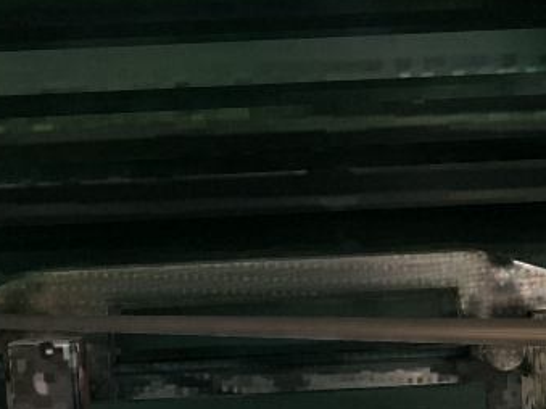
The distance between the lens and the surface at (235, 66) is 4 inches.
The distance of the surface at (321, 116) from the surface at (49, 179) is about 2 inches.
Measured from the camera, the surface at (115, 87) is 4 inches away.
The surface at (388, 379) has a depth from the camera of 4 inches.
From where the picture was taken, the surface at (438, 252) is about 4 inches away.
